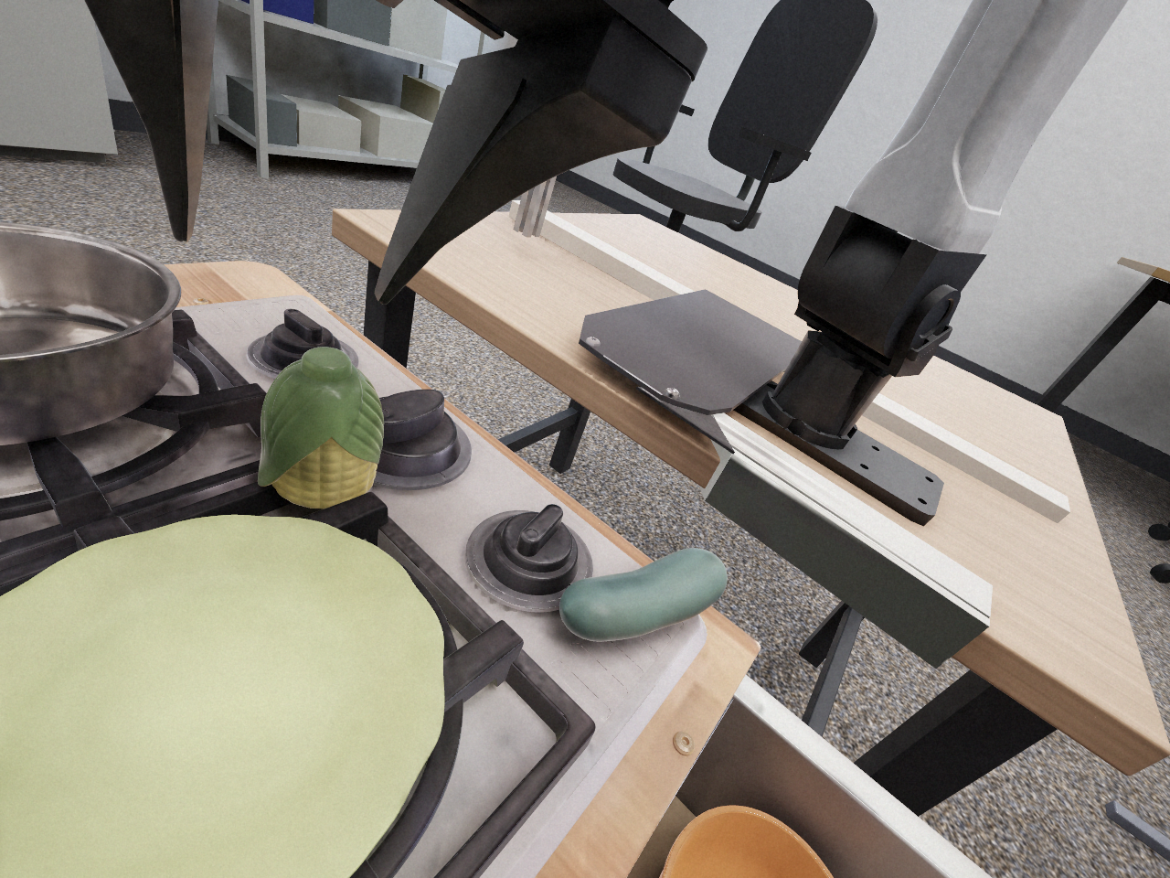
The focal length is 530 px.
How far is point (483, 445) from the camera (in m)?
0.25
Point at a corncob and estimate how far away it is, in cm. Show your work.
Position in the image: (324, 455)
Edges: (318, 508), (326, 346)
Span in pixels = √((326 - 318)² + (508 - 346)²) = 162 px
Physical span ≈ 5.3 cm
Distance from the camera = focal length × physical span / span in pixels = 530 × 5.3 / 162 = 17.3 cm
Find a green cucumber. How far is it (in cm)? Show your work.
Position in the image: (639, 606)
Edges: (636, 569), (654, 631)
Span in pixels = √((654 - 636)² + (631 - 569)²) = 65 px
Physical span ≈ 2.2 cm
Distance from the camera = focal length × physical span / span in pixels = 530 × 2.2 / 65 = 17.9 cm
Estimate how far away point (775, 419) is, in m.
0.38
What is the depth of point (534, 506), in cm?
22.9
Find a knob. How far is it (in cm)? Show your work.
Position in the image: (546, 542)
Edges: (489, 569), (575, 540)
Span in pixels = √((575 - 489)² + (569 - 540)²) = 91 px
Physical span ≈ 3.5 cm
Distance from the camera = focal length × physical span / span in pixels = 530 × 3.5 / 91 = 20.4 cm
